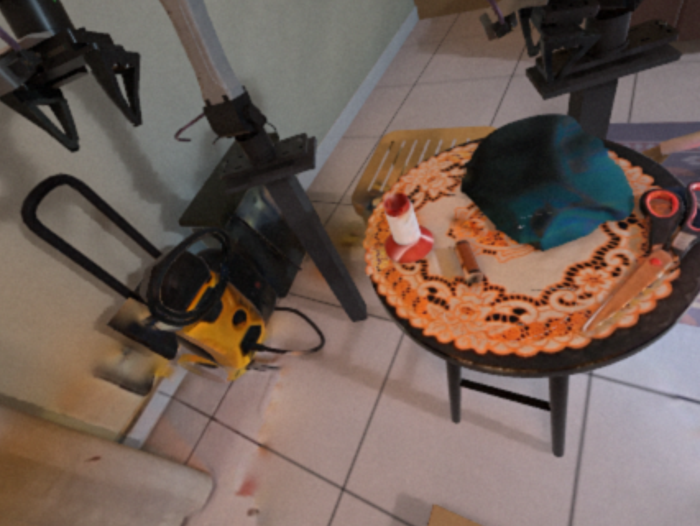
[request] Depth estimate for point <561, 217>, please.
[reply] 50.8 cm.
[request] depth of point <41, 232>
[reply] 83.9 cm.
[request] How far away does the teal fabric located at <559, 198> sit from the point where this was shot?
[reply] 52.8 cm.
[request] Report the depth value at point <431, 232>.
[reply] 57.5 cm.
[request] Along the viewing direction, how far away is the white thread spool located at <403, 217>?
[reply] 50.7 cm.
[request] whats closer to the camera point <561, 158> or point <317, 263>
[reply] Point <561, 158>.
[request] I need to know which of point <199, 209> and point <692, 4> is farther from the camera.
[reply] Point <692, 4>.
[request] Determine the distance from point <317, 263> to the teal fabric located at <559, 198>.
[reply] 65.9 cm.
